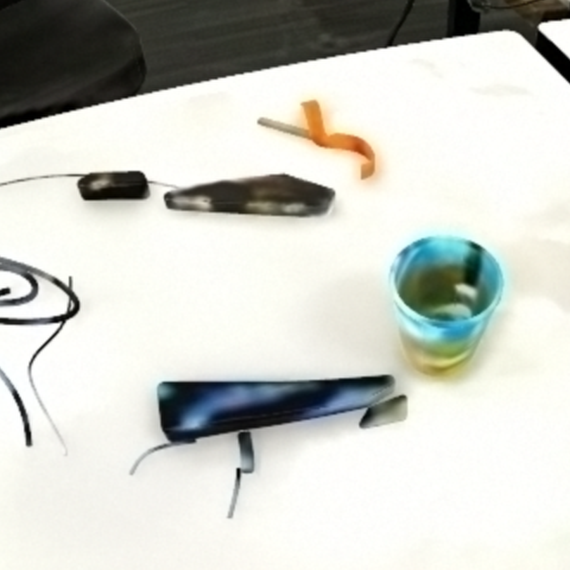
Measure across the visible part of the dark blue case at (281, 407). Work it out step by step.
Physical span: about 13.9 cm
Edge pixels: (159, 412), (371, 405)
Span in pixels = sqrt((371 - 159)^2 + (412 - 405)^2) = 212 px
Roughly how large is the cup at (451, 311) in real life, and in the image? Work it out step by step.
Physical span: about 9.3 cm
Edge pixels: (437, 235), (462, 369)
Span in pixels = sqrt((462 - 437)^2 + (369 - 235)^2) = 136 px
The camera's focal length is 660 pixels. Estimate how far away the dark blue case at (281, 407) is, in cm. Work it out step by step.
Distance from the camera = focal length * physical span / span in pixels = 660 * 13.9 / 212 = 43.3 cm
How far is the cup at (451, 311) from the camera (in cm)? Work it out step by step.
Distance from the camera = focal length * physical span / span in pixels = 660 * 9.3 / 136 = 45.1 cm
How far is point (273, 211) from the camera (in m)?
0.557
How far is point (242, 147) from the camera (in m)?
0.634
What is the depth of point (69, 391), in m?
0.439
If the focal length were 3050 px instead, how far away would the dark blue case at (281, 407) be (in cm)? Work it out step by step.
Distance from the camera = focal length * physical span / span in pixels = 3050 * 13.9 / 212 = 200.0 cm
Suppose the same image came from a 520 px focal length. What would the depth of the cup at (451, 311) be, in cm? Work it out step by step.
Distance from the camera = focal length * physical span / span in pixels = 520 * 9.3 / 136 = 35.6 cm
